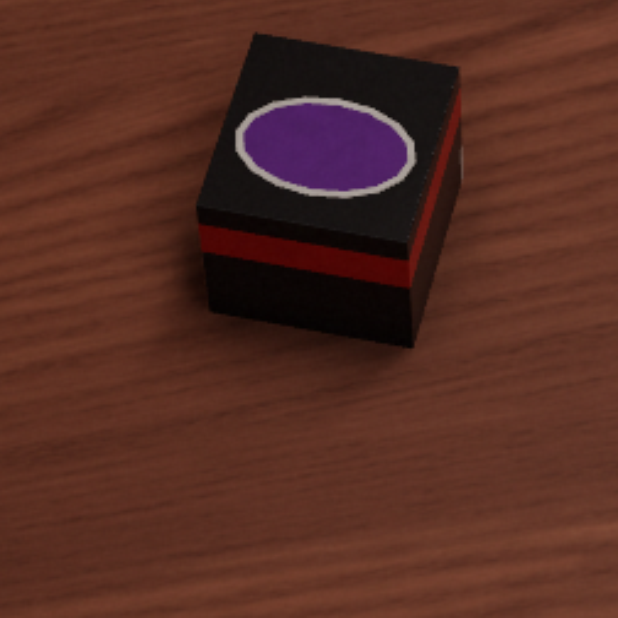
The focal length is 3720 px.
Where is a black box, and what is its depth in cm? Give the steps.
Position in the image: (285, 202)
Edges: (304, 328), (355, 49)
Size in pixels = √((355 − 304)² + (328 − 49)²) = 284 px
True size ≈ 5.6 cm
Depth = focal length × true size ÷ size in pixels = 3720 × 5.6 ÷ 284 = 73.4 cm
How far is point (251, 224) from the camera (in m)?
0.713
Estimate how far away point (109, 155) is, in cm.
76.7
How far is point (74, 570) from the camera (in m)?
0.707
